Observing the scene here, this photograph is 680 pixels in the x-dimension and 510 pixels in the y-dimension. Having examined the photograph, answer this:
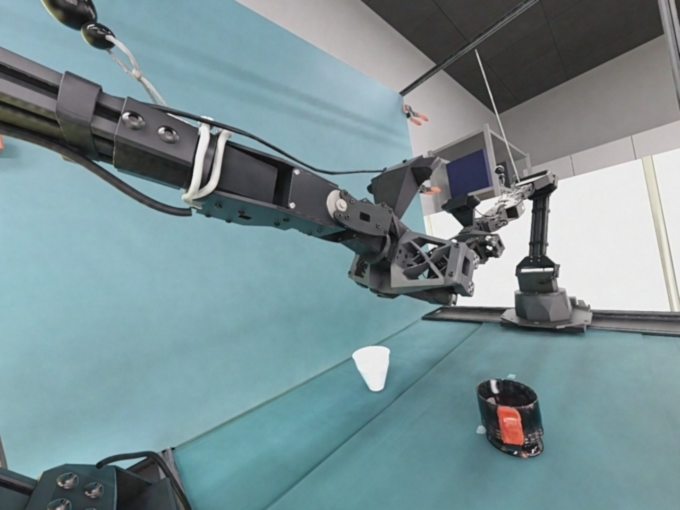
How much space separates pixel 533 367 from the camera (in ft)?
1.707

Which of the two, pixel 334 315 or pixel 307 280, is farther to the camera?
pixel 334 315

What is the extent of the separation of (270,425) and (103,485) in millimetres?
390

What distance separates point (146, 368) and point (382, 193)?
0.505m

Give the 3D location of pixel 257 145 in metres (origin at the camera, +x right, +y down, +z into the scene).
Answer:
(-0.212, -0.282, 0.639)

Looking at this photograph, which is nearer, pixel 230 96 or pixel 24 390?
pixel 24 390

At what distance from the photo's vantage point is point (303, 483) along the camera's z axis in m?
0.329

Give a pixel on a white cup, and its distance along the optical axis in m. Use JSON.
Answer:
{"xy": [375, 374], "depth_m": 0.510}

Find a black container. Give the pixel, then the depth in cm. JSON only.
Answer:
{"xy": [516, 412], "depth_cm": 30.0}

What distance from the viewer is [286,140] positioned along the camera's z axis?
0.700 metres

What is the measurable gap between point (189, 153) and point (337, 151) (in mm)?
752

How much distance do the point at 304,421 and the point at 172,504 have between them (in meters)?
0.361

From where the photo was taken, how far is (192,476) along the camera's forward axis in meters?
0.372

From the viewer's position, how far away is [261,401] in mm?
546

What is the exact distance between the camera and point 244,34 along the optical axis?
65.4 cm

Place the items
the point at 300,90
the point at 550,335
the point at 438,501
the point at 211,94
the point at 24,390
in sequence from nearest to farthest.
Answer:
the point at 438,501
the point at 24,390
the point at 211,94
the point at 550,335
the point at 300,90

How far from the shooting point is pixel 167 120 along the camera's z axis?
13.4 cm

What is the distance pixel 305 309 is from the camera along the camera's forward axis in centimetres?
66.9

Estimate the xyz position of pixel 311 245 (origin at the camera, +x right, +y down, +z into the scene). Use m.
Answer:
(-0.083, -0.028, 0.709)
